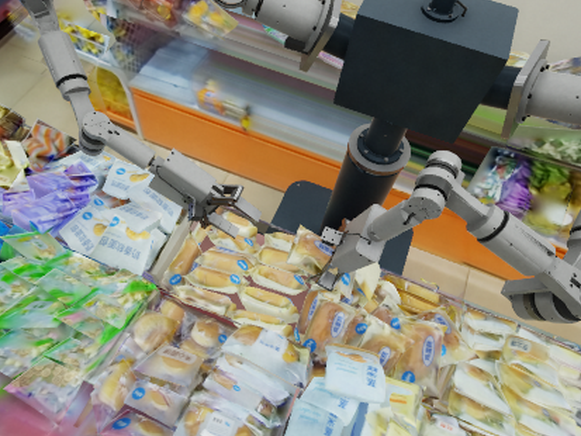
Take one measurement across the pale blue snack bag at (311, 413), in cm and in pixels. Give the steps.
Real size ≈ 7.6 cm
Endpoints: (294, 405), (342, 428)
Size in the image = √((342 − 294)² + (428 − 405)²) = 53 px
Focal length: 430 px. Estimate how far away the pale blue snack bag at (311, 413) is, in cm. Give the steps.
Distance from the camera = focal length × real size ÷ size in the image = 430 × 7.6 ÷ 53 = 61.7 cm
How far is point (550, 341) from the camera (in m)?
0.978
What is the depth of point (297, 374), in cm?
78.3
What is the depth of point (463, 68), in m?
0.782
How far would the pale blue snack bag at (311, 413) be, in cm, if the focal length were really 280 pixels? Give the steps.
Distance from the camera = focal length × real size ÷ size in the image = 280 × 7.6 ÷ 53 = 40.2 cm
